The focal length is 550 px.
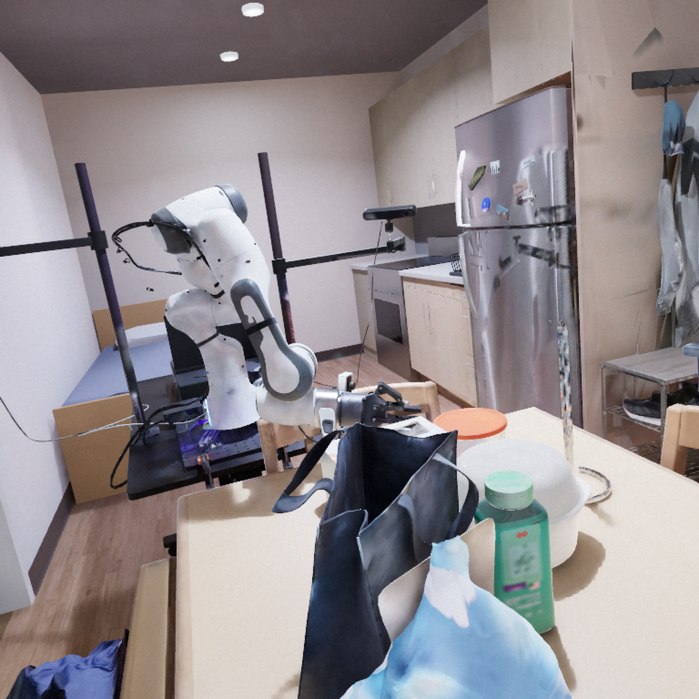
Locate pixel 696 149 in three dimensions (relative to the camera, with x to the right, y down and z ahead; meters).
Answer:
(1.332, -0.766, 2.094)

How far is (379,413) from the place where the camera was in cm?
118.6

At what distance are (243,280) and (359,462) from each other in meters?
0.492

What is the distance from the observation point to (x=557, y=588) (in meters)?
0.754

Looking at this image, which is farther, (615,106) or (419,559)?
(615,106)

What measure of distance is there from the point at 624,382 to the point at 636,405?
20.6 centimetres

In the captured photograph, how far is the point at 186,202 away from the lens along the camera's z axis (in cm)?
116.3

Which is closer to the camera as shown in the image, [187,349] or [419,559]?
[419,559]

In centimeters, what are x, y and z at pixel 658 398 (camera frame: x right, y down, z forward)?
(114.1, 18.0, 201.6)

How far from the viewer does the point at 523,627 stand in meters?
0.495

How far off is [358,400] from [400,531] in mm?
592

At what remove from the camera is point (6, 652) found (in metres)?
1.921

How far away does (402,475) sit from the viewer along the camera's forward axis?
746 millimetres

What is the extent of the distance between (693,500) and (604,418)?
1.419m

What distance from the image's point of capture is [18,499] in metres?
2.262

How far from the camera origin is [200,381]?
6.208 ft

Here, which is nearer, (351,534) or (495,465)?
(351,534)
